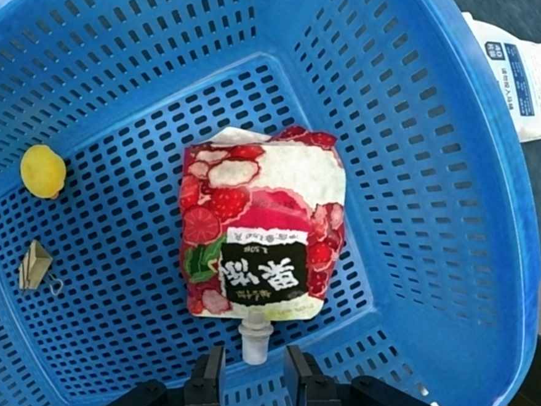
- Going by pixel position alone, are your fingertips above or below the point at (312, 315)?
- Below.
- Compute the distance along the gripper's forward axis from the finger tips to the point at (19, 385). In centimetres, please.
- 1.1 centimetres.
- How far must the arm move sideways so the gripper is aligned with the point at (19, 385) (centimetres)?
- Left 18.1 centimetres.
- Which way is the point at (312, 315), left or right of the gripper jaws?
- Right.
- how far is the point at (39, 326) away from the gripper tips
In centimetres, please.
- 16.8 centimetres.
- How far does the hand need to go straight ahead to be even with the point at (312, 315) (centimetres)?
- 1.4 centimetres.
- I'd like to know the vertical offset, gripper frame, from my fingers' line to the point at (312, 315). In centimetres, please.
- Up 2.4 centimetres.
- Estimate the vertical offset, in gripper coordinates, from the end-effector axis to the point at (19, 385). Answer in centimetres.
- Down 5.9 centimetres.
